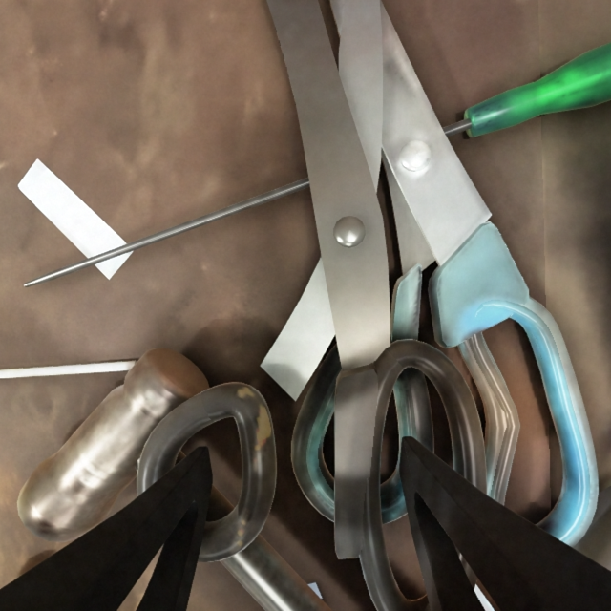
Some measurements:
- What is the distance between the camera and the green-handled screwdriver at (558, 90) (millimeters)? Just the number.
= 110
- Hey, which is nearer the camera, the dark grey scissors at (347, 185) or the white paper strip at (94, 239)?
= dark grey scissors
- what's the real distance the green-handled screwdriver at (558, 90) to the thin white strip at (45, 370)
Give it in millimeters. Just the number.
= 216
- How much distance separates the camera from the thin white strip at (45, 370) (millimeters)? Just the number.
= 147
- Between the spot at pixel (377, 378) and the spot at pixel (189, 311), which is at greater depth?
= spot at pixel (189, 311)
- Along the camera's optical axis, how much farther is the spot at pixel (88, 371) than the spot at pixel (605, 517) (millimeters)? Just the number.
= 31
